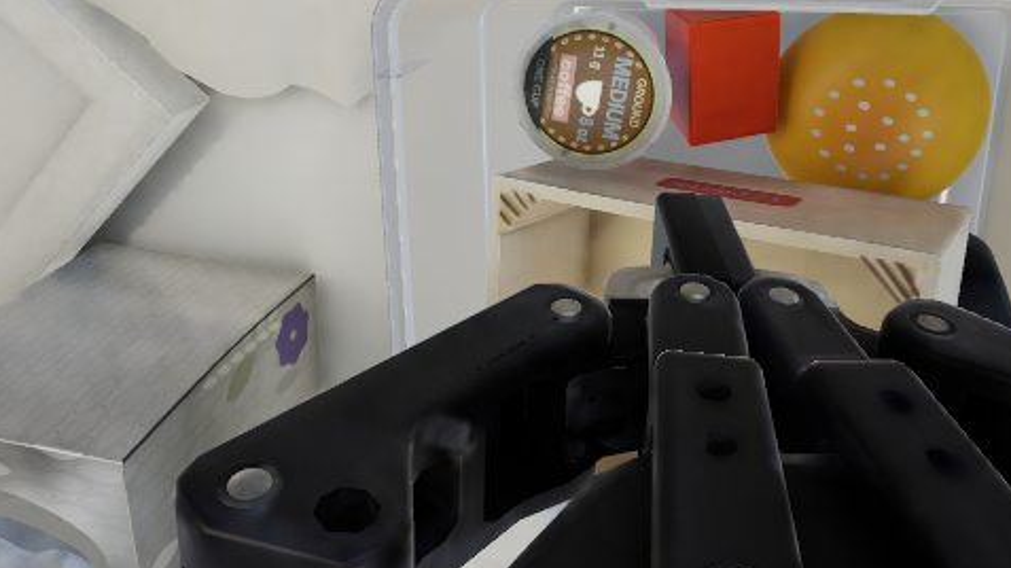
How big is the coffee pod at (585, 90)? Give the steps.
Physical size ≈ 5.1 cm
Endpoints: (511, 90), (671, 90)
Size in the image = 671 - 511 = 160 px
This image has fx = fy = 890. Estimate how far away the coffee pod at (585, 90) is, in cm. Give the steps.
Depth = focal length * physical size / size in the image = 890 * 5.1 / 160 = 28.4 cm
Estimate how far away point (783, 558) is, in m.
0.07
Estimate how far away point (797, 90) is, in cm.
29.0
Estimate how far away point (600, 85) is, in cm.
27.6
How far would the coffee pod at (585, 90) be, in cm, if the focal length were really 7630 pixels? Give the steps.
Depth = focal length * physical size / size in the image = 7630 * 5.1 / 160 = 243.2 cm
